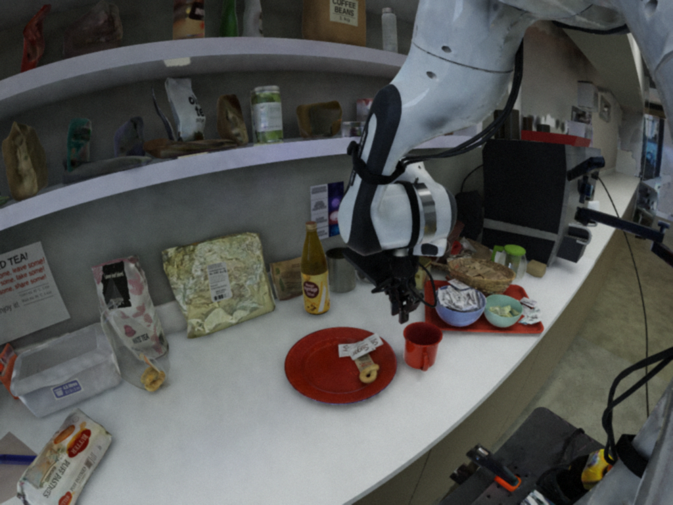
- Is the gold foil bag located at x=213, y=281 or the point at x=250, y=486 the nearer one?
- The point at x=250, y=486 is closest.
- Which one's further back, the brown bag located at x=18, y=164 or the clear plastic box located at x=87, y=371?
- That's the clear plastic box.
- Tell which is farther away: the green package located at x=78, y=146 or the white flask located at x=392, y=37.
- The white flask is farther.
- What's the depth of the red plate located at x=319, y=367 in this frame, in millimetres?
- Looks like 694 mm.
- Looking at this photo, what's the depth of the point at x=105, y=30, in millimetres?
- That's 408 mm.
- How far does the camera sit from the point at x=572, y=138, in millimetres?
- Around 844 mm.
